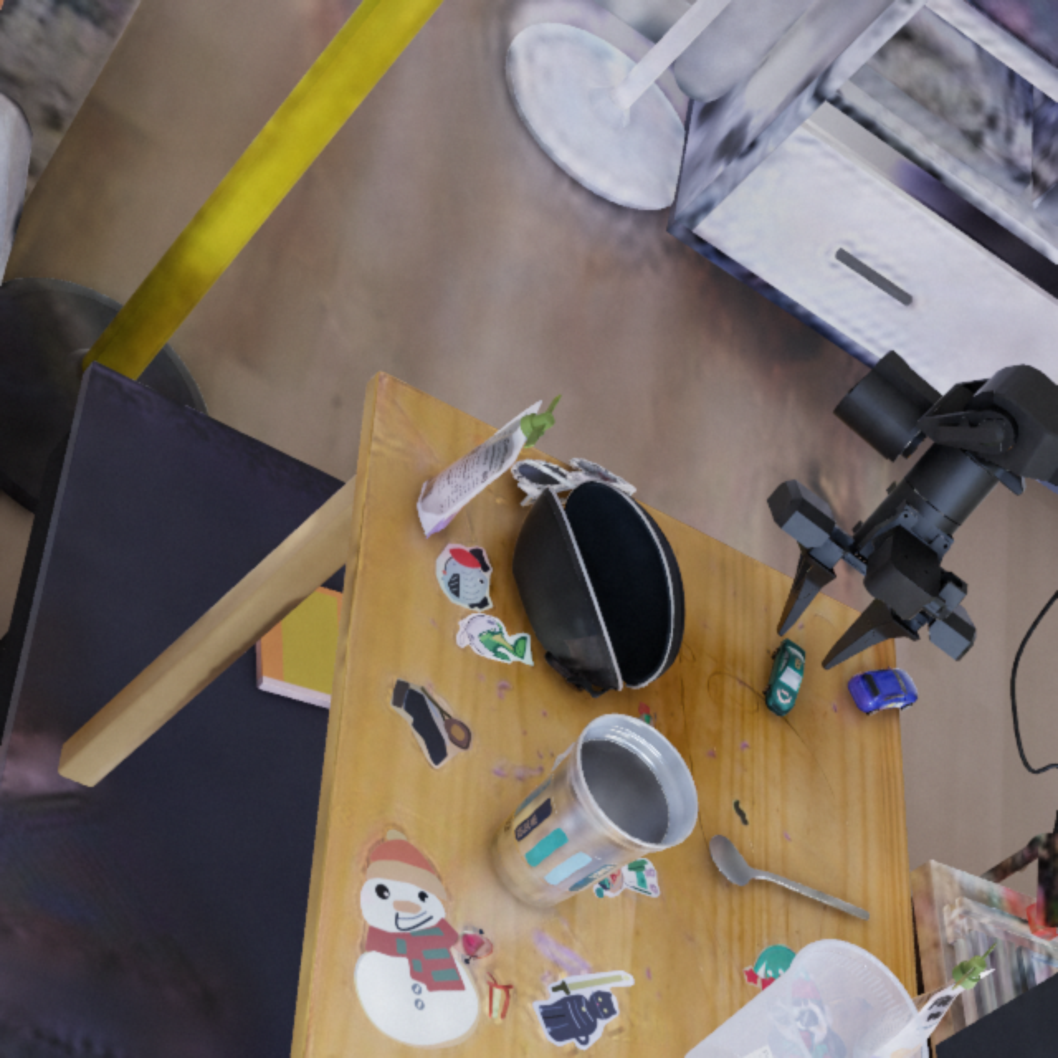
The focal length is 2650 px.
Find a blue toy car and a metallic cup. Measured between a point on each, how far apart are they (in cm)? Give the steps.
Blue toy car: pixel (865, 688), depth ≈ 208.9 cm
Metallic cup: pixel (584, 815), depth ≈ 169.4 cm
Offset in the image plane ≈ 23.7 cm
Depth offset = 208.9 - 169.4 = 39.5 cm
Distance = √(offset in the image plane² + depth offset²) = √(23.7² + 39.5²) = 46.1 cm
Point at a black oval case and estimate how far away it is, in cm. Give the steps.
Location: (607, 607)
Edge pixels: (524, 609), (675, 559)
Apparent span = √((675 - 524)² + (609 - 559)²) = 159 px
Physical span ≈ 11.6 cm
Distance from the camera = focal length · physical span / apparent span = 2650 · 11.6 / 159 = 193.3 cm
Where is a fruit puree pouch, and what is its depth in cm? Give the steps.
Location: (448, 498)
Edge pixels: (420, 518), (538, 408)
Apparent span = √((538 - 420)² + (518 - 408)²) = 161 px
Physical span ≈ 11.8 cm
Distance from the camera = focal length · physical span / apparent span = 2650 · 11.8 / 161 = 194.2 cm
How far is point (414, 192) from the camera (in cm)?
371.3
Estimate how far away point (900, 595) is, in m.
1.96
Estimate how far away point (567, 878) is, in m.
1.74
